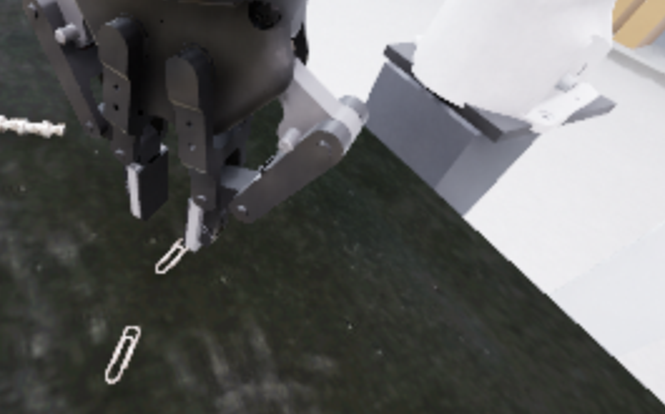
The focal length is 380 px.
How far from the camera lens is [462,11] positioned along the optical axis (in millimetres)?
412

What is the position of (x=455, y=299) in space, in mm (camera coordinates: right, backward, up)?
(63, -264, -57)

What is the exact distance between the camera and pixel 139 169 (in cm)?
15.3

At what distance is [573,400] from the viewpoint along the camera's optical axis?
0.247 meters

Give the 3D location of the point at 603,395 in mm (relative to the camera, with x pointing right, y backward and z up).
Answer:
(133, -257, -102)

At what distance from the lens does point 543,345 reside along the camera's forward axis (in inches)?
10.46

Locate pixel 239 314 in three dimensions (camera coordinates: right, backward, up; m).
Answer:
(-0.057, -0.200, -0.059)

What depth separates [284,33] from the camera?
0.328 feet

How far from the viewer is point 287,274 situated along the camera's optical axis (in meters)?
0.229

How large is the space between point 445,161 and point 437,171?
1.5 cm

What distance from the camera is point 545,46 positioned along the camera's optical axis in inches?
15.61

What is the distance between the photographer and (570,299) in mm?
520

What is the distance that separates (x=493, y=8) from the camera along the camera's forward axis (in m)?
0.391

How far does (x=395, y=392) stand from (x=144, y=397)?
0.124 metres

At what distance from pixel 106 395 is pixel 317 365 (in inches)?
4.08

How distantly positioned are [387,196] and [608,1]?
0.263m
